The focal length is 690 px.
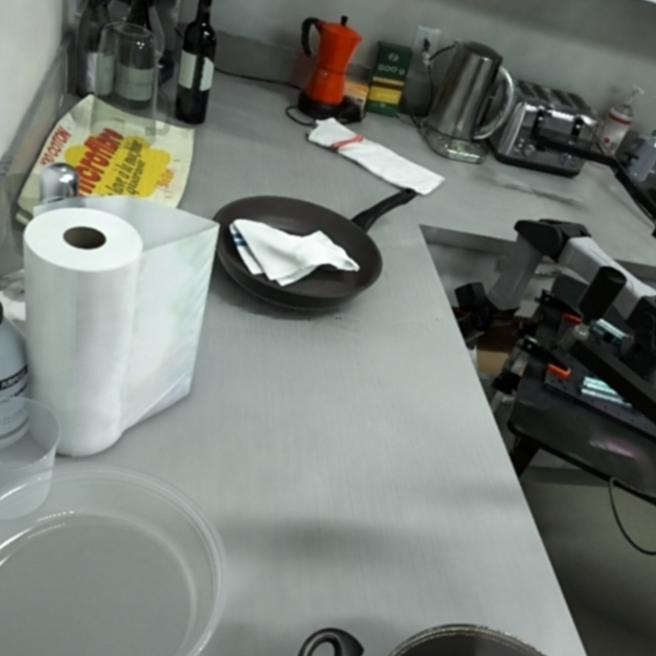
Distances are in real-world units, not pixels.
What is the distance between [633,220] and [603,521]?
1024mm

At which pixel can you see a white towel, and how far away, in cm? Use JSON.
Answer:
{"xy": [374, 158], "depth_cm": 172.6}

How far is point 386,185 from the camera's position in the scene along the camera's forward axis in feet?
5.421

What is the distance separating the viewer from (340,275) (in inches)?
50.98

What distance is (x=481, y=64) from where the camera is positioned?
1.810m

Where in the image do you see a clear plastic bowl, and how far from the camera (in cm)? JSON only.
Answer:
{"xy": [139, 591], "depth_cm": 71.7}

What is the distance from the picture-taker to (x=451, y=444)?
1.029 metres

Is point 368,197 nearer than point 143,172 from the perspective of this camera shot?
No

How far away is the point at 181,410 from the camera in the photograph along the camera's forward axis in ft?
3.102

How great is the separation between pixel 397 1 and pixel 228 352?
1261 mm

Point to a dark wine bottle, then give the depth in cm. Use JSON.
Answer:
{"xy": [196, 90], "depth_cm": 157.4}

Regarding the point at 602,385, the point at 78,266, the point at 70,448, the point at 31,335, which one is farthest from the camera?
the point at 602,385

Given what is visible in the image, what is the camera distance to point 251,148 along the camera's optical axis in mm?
1617

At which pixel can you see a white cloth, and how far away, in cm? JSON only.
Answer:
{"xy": [276, 246], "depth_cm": 123.2}

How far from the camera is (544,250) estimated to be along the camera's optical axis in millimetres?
1388

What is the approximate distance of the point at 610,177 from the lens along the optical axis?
2.113m

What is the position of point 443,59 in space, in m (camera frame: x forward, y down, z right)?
(1.978, -0.765, 0.329)

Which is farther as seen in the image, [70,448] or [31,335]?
[70,448]

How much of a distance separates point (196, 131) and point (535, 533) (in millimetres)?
1156

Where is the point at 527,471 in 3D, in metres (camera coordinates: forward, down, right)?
(2.288, 0.482, 0.672)

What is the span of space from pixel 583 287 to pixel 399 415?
0.747m
